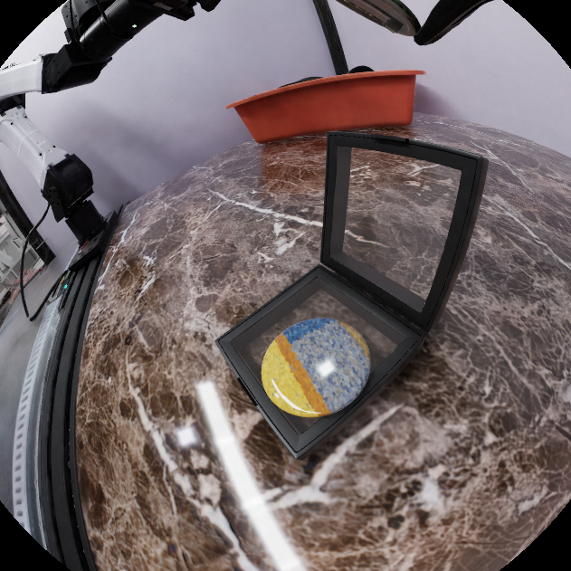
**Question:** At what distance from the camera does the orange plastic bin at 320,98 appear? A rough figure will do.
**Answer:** roughly 0.33 m

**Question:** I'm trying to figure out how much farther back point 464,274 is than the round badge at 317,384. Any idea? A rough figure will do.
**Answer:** roughly 0.03 m

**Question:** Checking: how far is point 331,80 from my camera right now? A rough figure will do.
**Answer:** roughly 0.29 m

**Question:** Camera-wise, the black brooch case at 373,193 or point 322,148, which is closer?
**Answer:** the black brooch case at 373,193

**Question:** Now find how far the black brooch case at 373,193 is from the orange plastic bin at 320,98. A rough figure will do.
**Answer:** roughly 0.38 m

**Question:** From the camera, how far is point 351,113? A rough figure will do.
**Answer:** roughly 0.35 m

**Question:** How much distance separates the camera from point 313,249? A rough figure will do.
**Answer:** roughly 0.16 m

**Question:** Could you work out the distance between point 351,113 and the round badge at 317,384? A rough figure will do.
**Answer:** roughly 0.44 m

